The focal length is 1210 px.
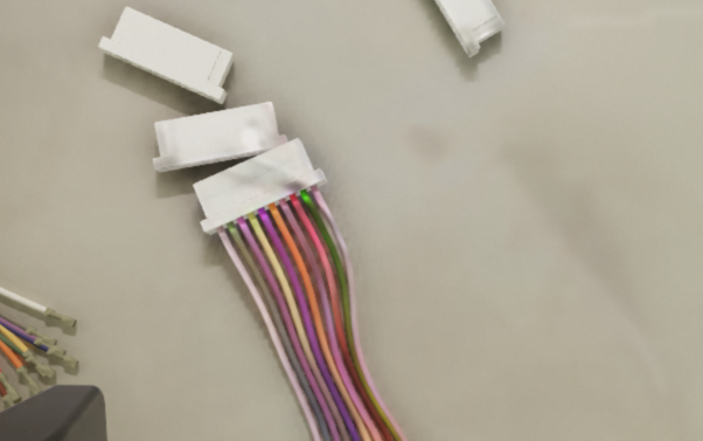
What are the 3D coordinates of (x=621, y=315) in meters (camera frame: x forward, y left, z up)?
(0.217, -0.049, -0.017)

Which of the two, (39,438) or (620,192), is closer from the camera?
(39,438)

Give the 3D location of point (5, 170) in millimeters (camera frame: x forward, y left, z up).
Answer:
(222, 62, 9)

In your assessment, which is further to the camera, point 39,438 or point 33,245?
point 33,245

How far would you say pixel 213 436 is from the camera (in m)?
0.217

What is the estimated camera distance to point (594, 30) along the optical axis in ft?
0.727

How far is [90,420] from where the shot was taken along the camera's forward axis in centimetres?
10.4

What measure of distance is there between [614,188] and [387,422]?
0.059m

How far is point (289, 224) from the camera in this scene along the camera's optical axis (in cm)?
22.0

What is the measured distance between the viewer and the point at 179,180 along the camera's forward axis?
221 mm

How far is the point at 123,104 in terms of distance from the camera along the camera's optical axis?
0.222m

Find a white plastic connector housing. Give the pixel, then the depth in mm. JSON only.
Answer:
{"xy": [189, 60], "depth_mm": 218}

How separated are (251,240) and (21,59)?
54 millimetres

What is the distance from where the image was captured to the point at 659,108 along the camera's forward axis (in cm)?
22.0

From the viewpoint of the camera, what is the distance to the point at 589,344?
21.7 cm

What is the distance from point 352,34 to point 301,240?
0.039 meters

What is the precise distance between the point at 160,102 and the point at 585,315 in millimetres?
86
